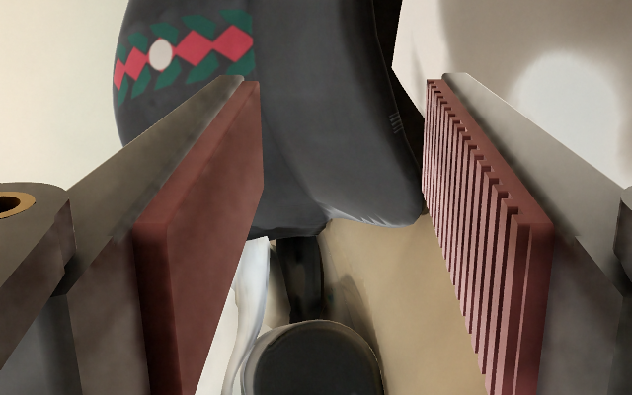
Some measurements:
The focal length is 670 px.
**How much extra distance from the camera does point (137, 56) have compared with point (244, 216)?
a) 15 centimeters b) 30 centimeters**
a) 15 centimeters

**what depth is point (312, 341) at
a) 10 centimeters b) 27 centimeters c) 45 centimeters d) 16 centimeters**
b) 27 centimeters

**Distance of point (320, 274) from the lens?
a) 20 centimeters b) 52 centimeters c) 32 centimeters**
c) 32 centimeters

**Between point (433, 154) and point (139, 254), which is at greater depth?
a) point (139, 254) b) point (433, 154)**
b) point (433, 154)

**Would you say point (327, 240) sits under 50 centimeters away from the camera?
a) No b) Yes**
b) Yes

